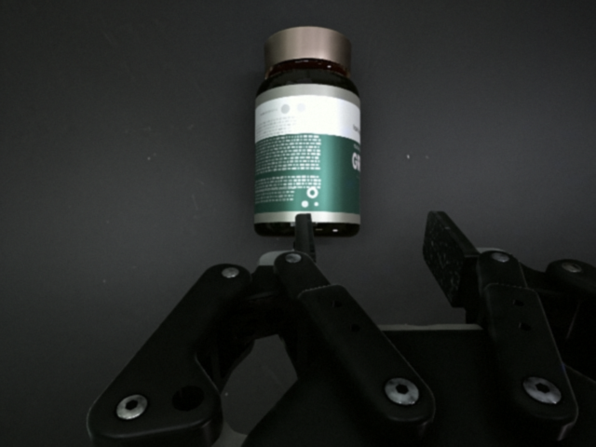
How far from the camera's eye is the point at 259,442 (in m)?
0.071

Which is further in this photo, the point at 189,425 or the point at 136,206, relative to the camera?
the point at 136,206

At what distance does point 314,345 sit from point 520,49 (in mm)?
286

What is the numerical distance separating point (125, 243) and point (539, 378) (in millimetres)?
256

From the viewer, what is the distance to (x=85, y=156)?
10.83 inches

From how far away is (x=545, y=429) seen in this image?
0.069 meters

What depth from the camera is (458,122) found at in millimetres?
284

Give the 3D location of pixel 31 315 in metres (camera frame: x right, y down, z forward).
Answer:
(-0.176, 0.061, 0.269)

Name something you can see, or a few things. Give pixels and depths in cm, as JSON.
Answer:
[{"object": "supplement bottle", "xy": [319, 168], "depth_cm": 21.5}]

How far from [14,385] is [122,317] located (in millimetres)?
82

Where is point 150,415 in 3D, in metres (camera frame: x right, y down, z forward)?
(-0.026, 0.034, 0.073)

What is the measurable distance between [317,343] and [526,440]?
0.156ft

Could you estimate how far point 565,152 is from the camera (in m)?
0.285

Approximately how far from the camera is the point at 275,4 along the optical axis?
0.932 ft

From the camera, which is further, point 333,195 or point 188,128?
point 188,128

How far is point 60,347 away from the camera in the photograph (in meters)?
0.269

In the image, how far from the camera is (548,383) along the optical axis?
73 millimetres

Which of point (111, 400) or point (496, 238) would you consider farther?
point (496, 238)
